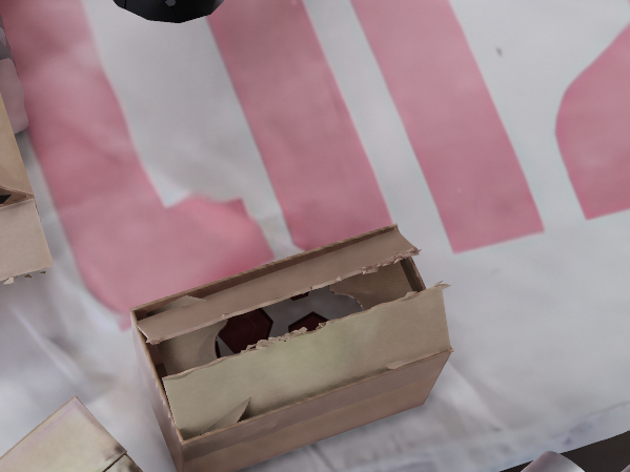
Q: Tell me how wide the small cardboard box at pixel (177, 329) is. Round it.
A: 23 cm
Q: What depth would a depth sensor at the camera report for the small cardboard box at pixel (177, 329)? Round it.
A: 105 cm
